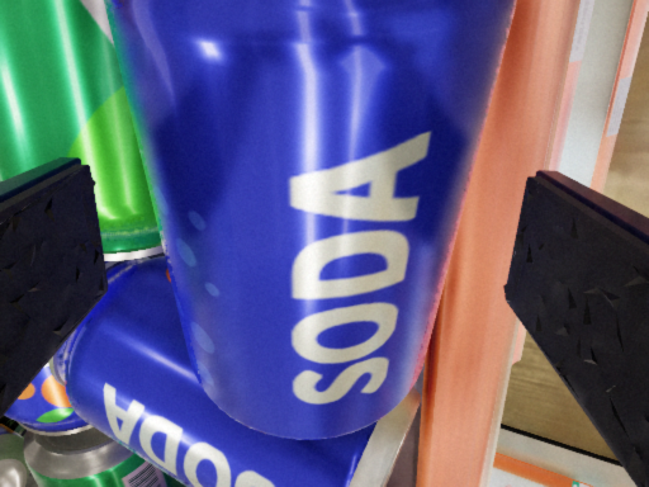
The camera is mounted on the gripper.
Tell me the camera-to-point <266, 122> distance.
6.4 centimeters
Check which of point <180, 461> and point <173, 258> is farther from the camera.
Point <180, 461>
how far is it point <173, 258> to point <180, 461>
7.8 centimeters
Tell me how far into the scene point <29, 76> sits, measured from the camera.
9.8 centimeters
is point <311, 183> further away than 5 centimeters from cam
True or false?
True
